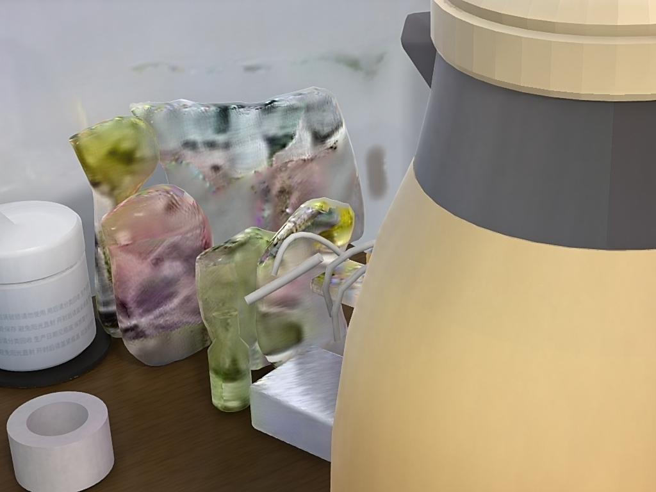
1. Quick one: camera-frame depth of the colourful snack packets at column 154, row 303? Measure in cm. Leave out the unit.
75.5
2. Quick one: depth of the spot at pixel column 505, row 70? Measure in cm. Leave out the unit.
31.3
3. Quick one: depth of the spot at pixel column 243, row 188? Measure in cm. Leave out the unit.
83.9
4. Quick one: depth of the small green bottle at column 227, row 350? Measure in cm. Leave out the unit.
71.0
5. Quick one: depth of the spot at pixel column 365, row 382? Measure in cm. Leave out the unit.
36.3
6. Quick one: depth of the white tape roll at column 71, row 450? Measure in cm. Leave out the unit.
65.3
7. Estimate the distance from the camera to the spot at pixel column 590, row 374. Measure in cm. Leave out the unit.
31.6
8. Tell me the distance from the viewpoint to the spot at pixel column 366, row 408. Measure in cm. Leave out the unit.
36.3
